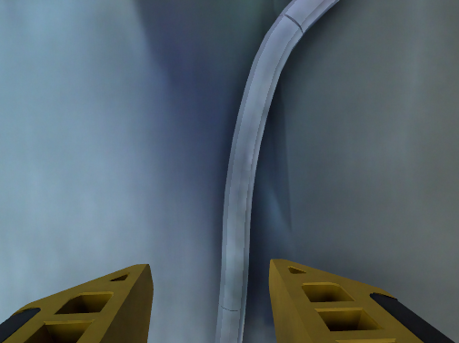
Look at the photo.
pixel <262, 127> lateral displacement from the gripper axis	right 21 millimetres
up-down alignment to pixel <262, 127>, tool frame	up 44 millimetres
pixel <106, 257> forward offset from the gripper tips along the gripper's pointing direction	32 millimetres
pixel <106, 257> left-right relation to gripper	left
